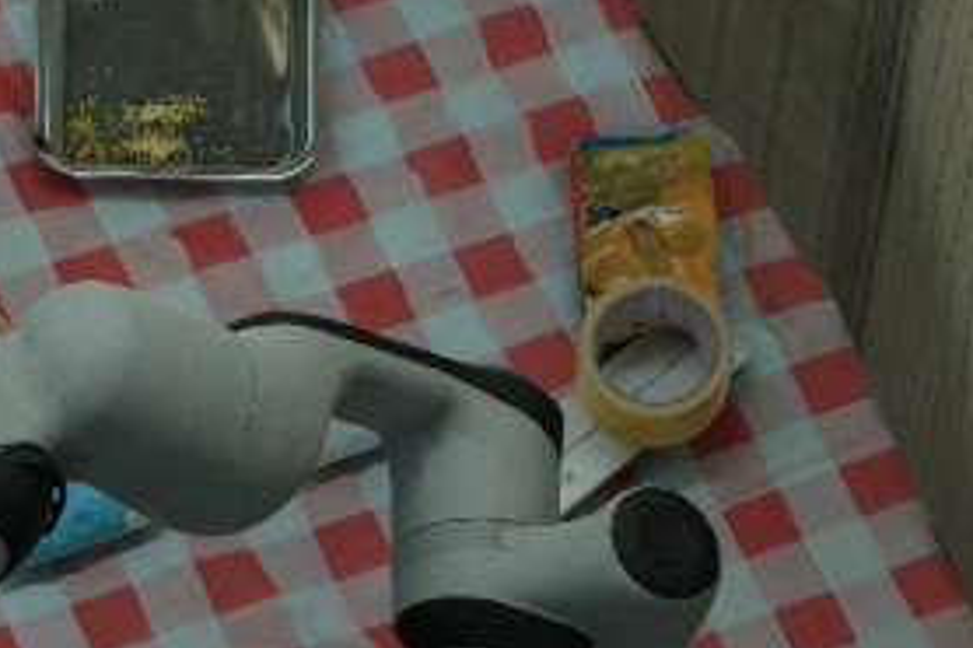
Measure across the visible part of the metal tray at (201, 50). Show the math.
Real span: about 18.3 cm
Edge pixels: (35, 21), (322, 21)
Span in the image = 322 - 35 = 287 px
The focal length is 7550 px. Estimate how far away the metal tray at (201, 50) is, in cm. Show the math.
Depth = focal length * real span / span in the image = 7550 * 18.3 / 287 = 481.4 cm
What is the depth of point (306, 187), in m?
4.775
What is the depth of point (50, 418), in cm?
397.9
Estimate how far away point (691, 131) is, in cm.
477.7
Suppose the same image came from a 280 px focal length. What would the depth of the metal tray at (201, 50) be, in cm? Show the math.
Depth = focal length * real span / span in the image = 280 * 18.3 / 287 = 17.9 cm
